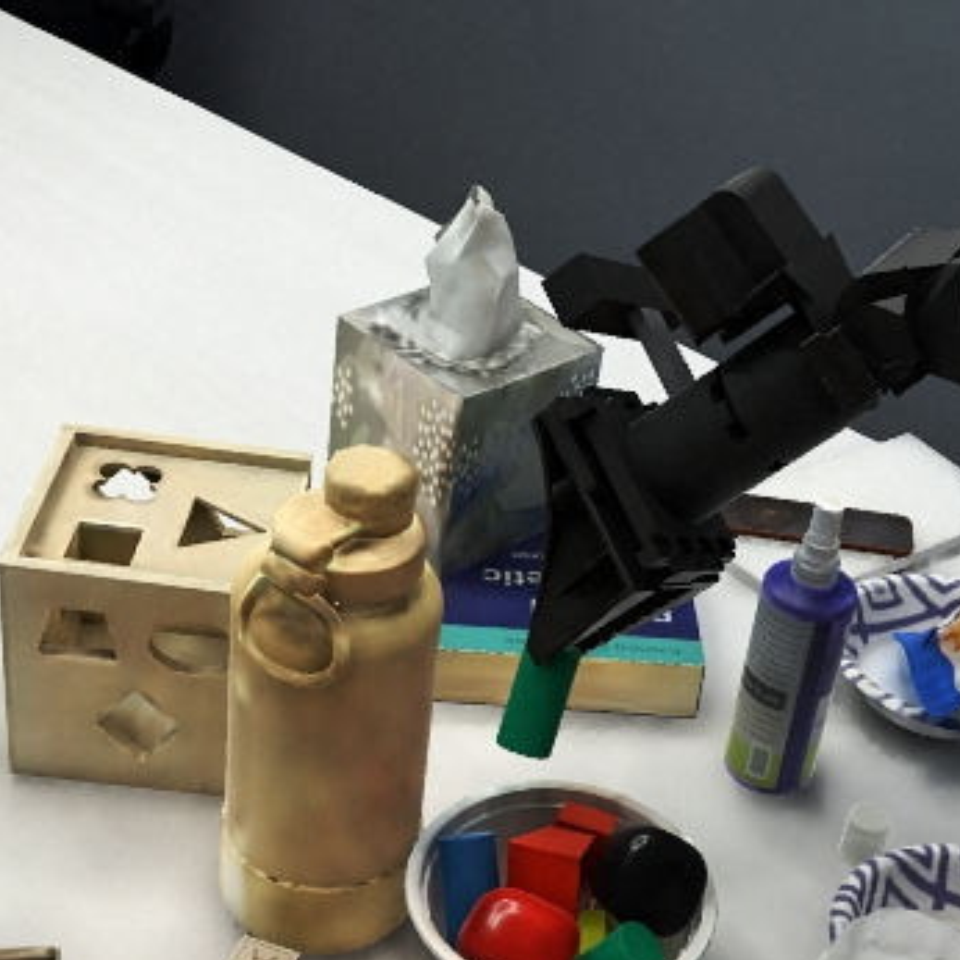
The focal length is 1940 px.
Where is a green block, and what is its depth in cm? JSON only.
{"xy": [536, 739], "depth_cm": 94.5}
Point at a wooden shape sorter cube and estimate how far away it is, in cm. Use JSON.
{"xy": [159, 664], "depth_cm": 99.7}
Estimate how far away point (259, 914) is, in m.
0.953
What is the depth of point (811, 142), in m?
2.659
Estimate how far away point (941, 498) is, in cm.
136.2
